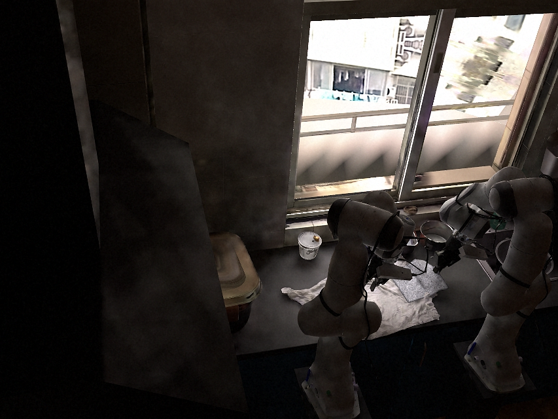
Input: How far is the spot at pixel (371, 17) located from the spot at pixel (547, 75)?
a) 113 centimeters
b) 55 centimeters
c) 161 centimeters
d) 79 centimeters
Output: d
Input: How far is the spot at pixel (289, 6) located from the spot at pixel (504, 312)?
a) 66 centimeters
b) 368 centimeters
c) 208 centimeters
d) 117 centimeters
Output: d
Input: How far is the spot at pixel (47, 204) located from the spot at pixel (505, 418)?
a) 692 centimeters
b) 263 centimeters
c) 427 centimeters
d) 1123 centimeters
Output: b
